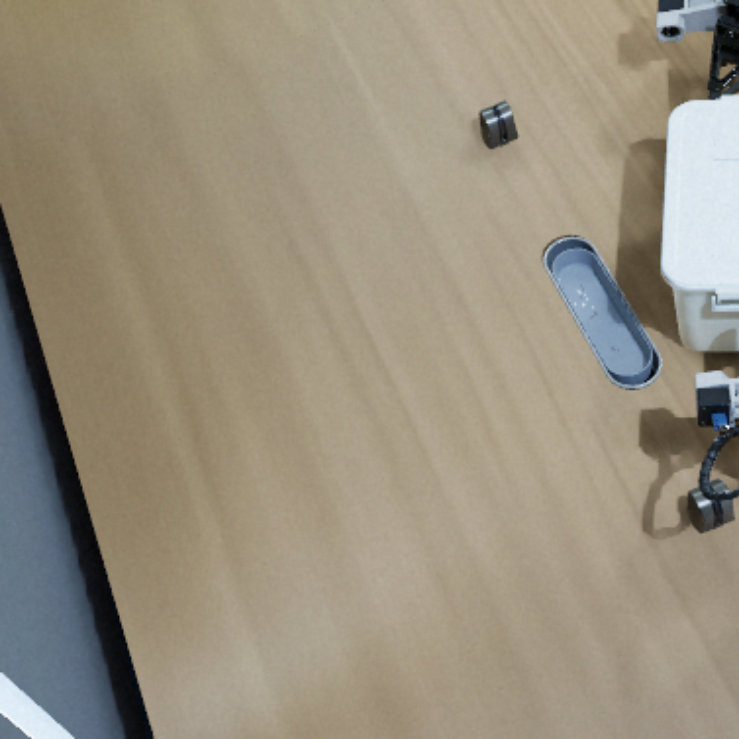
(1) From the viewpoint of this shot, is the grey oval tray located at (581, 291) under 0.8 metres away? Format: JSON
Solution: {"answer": false}
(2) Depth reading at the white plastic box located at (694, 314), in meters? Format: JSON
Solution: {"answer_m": 1.52}
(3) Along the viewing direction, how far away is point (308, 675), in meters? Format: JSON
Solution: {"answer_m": 1.48}
